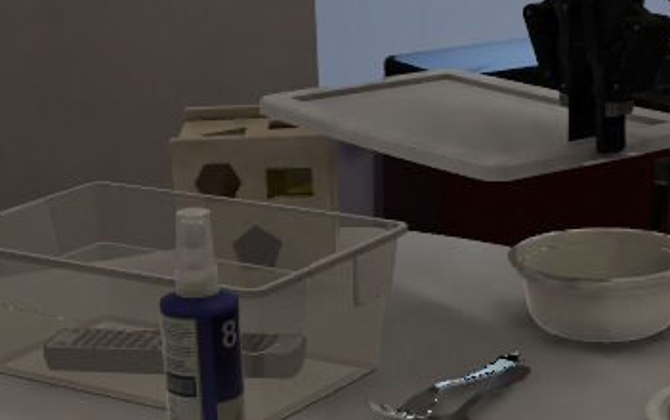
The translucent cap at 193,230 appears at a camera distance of 1.19 m.
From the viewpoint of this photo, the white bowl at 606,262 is 1.60 m away.
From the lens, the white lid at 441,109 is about 1.51 m away.
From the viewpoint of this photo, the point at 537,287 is 1.51 m away.
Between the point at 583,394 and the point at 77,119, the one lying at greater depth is the point at 77,119.
